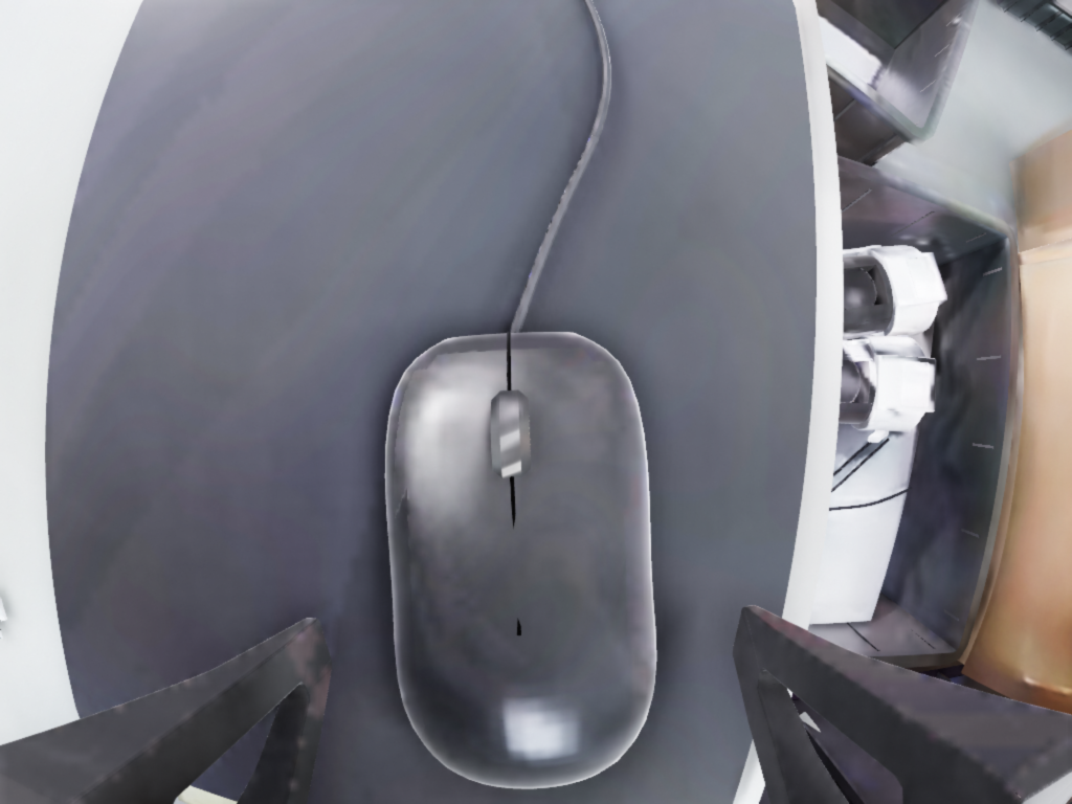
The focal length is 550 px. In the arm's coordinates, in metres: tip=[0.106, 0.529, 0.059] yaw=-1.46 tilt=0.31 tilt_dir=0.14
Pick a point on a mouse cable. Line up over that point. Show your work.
Mouse cable: pixel (537, 265)
Spot straight below the gripper: (531, 607)
Gap right in the image ≈ 0.003 m
Gap up in the image ≈ 0.081 m
Image right, in the arm's axes = (cos(yaw), sin(yaw)) = (cos(-1.46), sin(-1.46)) = (0.111, -0.994)
Image up, in the arm's axes = (-sin(yaw), cos(yaw)) = (0.994, 0.111)
Move = gap right × image right + gap up × image up = 0.003 × (0.111, -0.994) + 0.081 × (0.994, 0.111) = (0.081, 0.006) m
New position = tip + move = (0.106, 0.529) + (0.081, 0.006) = (0.187, 0.535) m
Distance to move = √(0.081² + 0.006²) = 0.081 m
Lined up already (within 0.02 m)? 0.081 ≥ 0.02, so no
